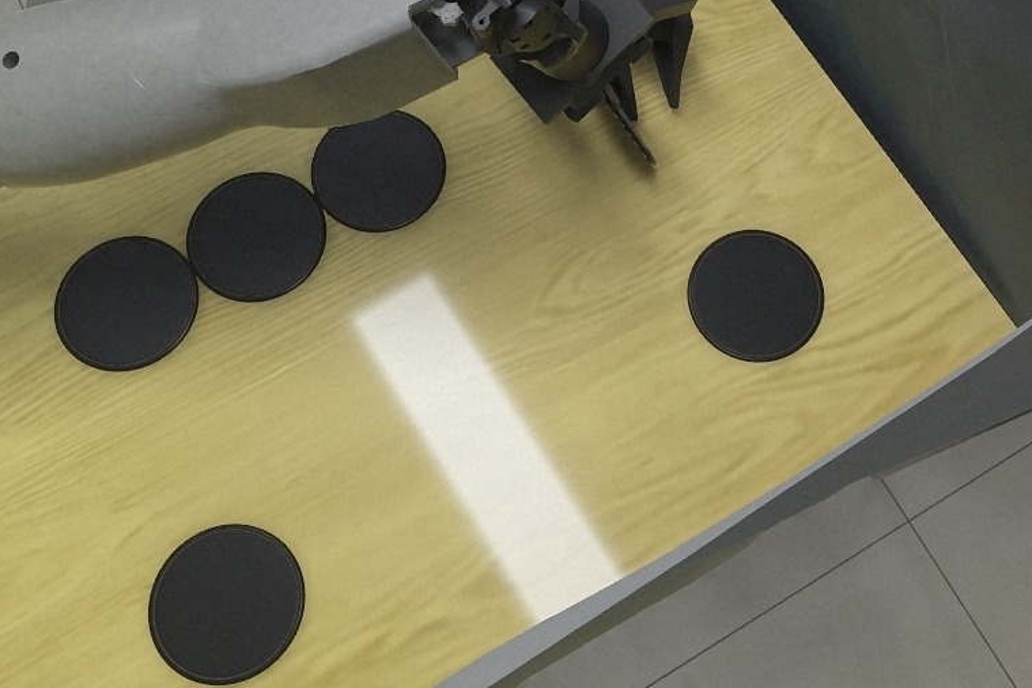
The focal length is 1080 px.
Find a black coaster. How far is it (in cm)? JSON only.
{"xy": [112, 309], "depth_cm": 87.4}
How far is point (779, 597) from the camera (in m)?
1.538
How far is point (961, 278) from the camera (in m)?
0.916
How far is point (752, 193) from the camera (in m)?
0.933
